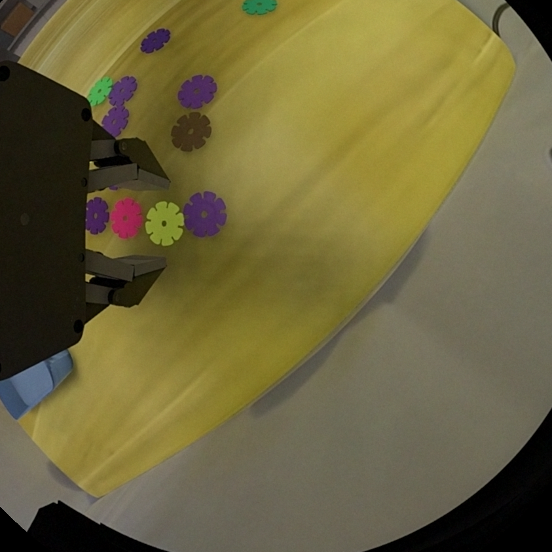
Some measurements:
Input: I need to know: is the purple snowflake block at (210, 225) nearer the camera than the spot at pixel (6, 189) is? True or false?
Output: False.
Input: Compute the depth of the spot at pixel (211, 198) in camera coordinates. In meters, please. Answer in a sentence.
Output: The z-distance from the camera to the spot at pixel (211, 198) is 0.163 m.
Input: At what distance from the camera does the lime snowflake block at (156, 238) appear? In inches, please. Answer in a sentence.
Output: The estimated depth of the lime snowflake block at (156, 238) from the camera is 6.7 in.
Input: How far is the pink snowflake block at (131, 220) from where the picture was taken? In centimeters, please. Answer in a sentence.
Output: The pink snowflake block at (131, 220) has a depth from the camera of 16.9 cm.
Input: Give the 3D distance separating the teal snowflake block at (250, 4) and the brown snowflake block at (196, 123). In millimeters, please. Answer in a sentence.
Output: The distance of the teal snowflake block at (250, 4) from the brown snowflake block at (196, 123) is about 136 mm.
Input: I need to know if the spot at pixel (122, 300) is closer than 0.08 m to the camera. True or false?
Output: False.
